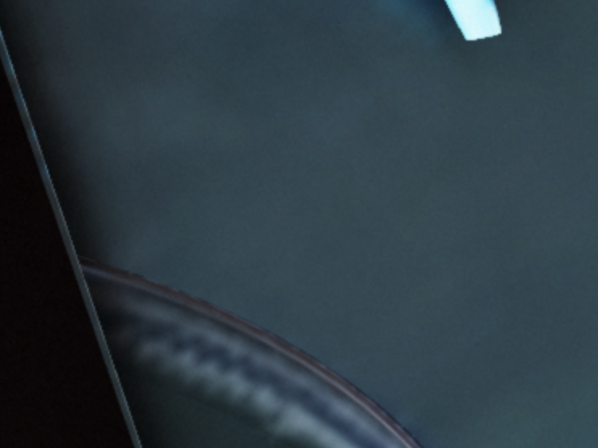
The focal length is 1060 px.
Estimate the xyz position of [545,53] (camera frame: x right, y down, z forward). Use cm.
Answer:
(3.9, -2.7, 16.7)

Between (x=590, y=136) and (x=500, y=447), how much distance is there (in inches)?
2.23

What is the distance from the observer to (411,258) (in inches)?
6.48

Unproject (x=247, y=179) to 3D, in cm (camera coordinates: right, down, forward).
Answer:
(-0.7, -0.6, 14.6)

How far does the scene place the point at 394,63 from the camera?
0.15m

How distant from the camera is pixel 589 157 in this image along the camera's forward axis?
178 mm

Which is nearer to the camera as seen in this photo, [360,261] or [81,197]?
[81,197]

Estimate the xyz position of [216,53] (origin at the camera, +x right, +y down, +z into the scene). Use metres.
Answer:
(-0.011, -0.022, 0.138)

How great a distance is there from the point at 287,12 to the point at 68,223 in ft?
0.13

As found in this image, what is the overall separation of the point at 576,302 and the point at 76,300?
0.314 feet

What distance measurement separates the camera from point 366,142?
0.506ft

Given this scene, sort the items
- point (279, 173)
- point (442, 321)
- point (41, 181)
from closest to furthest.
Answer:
point (41, 181) → point (279, 173) → point (442, 321)

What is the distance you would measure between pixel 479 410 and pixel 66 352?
8.1 centimetres

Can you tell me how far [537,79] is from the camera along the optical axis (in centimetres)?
16.8

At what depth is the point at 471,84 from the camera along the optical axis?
0.16 meters

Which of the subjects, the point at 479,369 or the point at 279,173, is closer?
the point at 279,173

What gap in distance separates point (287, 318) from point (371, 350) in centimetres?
1.7

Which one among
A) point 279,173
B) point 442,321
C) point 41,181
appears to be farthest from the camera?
point 442,321

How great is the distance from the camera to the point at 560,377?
19.0cm

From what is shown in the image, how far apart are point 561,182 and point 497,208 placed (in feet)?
0.05

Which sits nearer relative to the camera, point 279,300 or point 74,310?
point 74,310

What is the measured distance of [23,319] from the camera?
12.5 centimetres

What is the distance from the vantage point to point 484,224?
0.17m
